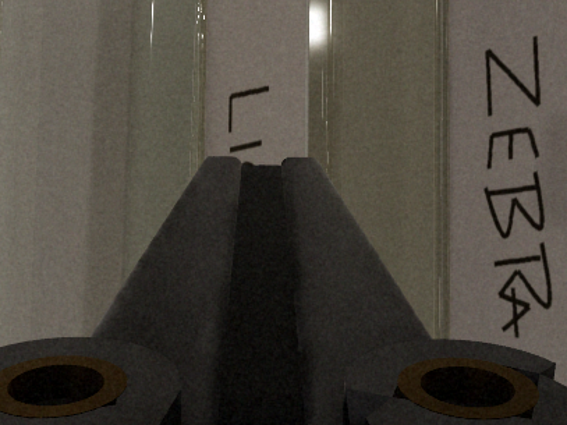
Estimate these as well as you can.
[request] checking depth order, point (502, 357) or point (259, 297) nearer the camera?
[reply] Point (502, 357)
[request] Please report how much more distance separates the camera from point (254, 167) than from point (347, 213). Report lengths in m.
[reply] 0.022 meters
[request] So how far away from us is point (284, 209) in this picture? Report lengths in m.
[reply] 0.089 meters
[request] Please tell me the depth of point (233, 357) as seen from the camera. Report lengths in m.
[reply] 0.055 meters
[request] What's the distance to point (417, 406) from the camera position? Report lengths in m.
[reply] 0.038 meters
